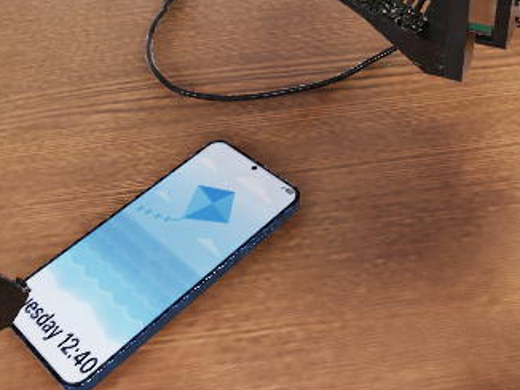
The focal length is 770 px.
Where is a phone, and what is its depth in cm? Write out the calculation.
Position in the image: (82, 315)
Endpoints: (33, 355), (257, 161)
Span in the image = √((257 - 33)² + (355 - 161)²) = 296 px
Actual span ≈ 15.6 cm
Distance = focal length × actual span / span in the image = 770 × 15.6 / 296 = 40.6 cm
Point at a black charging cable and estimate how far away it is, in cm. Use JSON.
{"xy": [377, 58], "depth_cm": 52.4}
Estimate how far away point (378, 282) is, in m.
0.40
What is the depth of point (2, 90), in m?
0.53
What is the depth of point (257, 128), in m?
0.49
